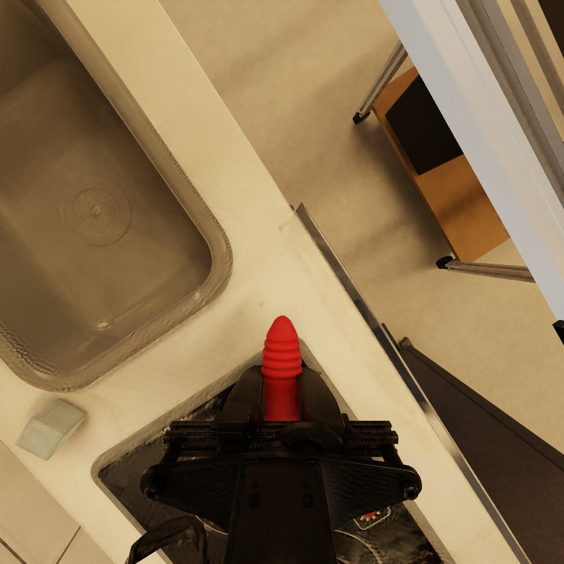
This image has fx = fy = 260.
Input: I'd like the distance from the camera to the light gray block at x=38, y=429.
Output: Approximately 17.1 cm.
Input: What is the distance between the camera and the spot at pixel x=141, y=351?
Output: Approximately 19.0 cm.
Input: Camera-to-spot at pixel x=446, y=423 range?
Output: Approximately 49.9 cm.
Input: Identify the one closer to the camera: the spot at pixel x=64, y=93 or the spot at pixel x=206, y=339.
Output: The spot at pixel x=206, y=339.
